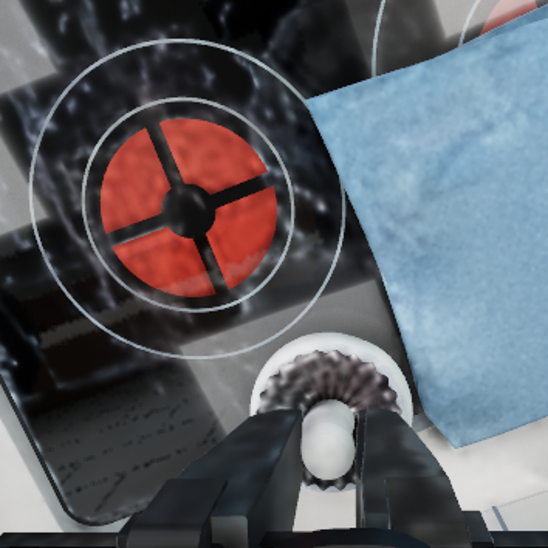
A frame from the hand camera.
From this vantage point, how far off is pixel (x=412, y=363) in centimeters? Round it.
12 cm.
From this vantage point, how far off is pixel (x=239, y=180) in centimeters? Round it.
13 cm.
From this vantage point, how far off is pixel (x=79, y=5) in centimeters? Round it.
13 cm.
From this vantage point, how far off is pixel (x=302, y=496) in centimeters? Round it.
15 cm.
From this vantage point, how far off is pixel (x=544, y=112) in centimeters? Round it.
11 cm.
